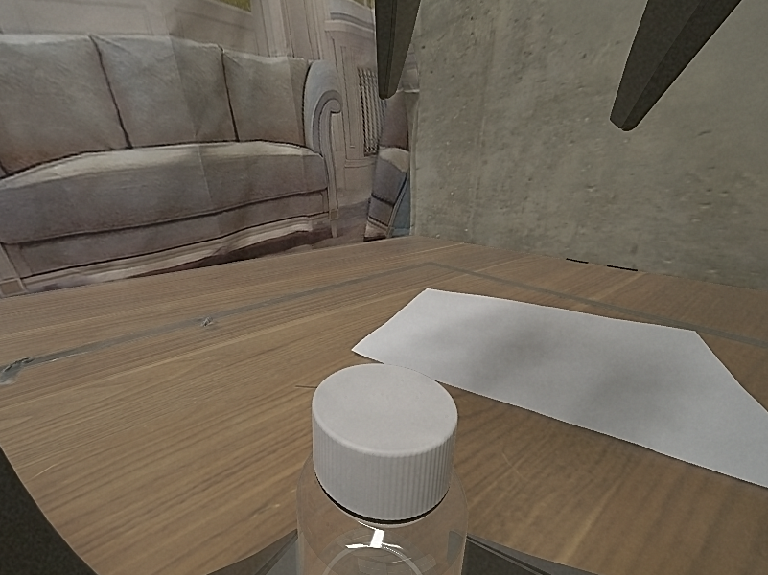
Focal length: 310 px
Lateral offset, tool tip to the white paper at (x=472, y=339)? (Unit: centimetres) Round it.
right 12 centimeters
Along the gripper's forward direction, how far do the fingertips have left to the white paper at (x=472, y=339)? (Unit: centimetres) Round it.
21 centimeters
